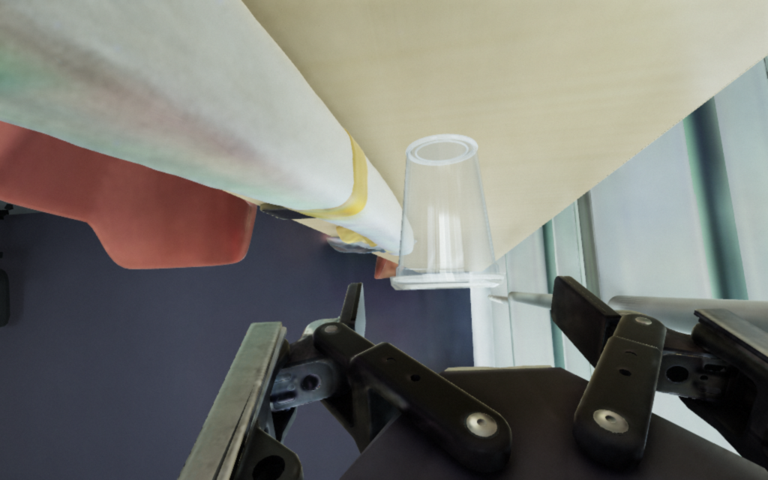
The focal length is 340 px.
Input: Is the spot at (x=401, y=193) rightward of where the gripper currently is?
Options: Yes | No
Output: No
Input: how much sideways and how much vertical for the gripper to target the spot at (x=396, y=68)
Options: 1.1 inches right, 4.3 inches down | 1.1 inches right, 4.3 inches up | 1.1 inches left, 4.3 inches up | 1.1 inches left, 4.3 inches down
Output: 1.1 inches left, 4.3 inches up
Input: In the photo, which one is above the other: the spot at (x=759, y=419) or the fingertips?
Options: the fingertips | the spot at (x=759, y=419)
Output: the fingertips
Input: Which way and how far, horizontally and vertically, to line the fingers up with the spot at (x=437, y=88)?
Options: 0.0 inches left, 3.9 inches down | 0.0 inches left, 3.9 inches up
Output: 0.0 inches left, 3.9 inches up
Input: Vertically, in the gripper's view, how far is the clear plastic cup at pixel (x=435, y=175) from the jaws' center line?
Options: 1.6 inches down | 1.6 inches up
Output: 1.6 inches up
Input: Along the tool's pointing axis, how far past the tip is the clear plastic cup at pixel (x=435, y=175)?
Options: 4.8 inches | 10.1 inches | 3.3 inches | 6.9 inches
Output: 4.8 inches
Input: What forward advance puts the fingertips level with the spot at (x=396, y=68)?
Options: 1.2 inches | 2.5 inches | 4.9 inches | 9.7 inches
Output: 2.5 inches
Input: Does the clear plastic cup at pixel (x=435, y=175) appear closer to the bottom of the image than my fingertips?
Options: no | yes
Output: no
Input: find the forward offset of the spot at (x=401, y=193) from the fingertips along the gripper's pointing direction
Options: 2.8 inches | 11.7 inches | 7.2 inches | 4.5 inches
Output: 11.7 inches
